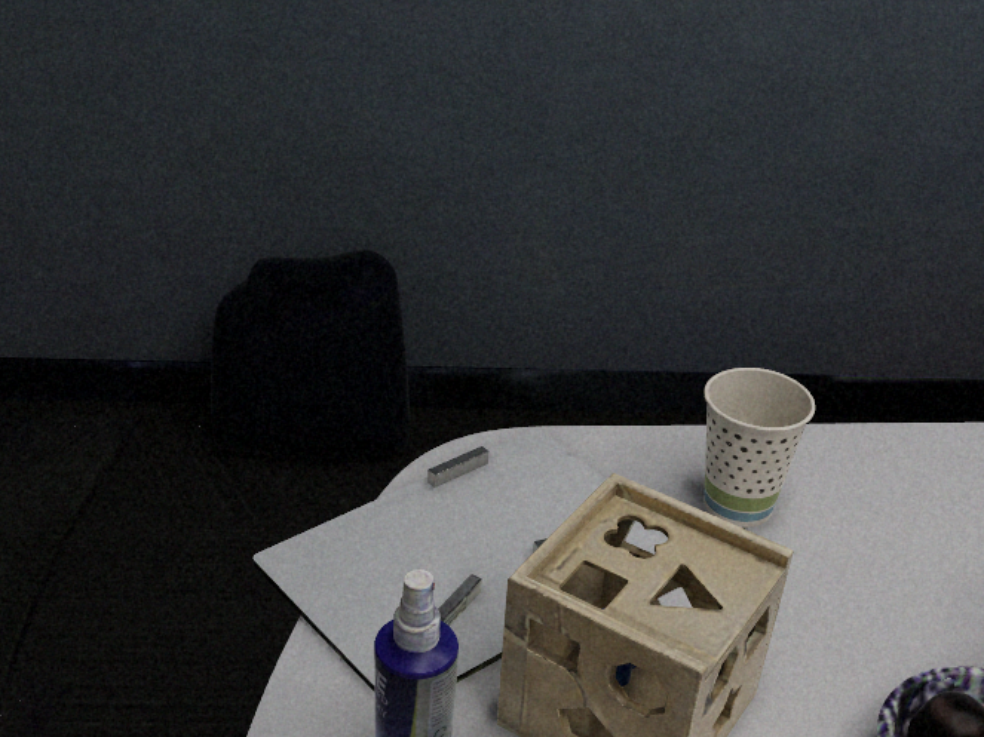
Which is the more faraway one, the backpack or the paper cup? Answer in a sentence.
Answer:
Comparing how far the backpack and the paper cup are from the camera, the farther is the backpack.
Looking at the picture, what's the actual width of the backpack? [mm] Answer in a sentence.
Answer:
The width across the backpack works out to 337 millimeters.
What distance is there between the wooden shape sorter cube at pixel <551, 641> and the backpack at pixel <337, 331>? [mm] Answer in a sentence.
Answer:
The distance of the wooden shape sorter cube at pixel <551, 641> from the backpack at pixel <337, 331> is about 1346 millimeters.
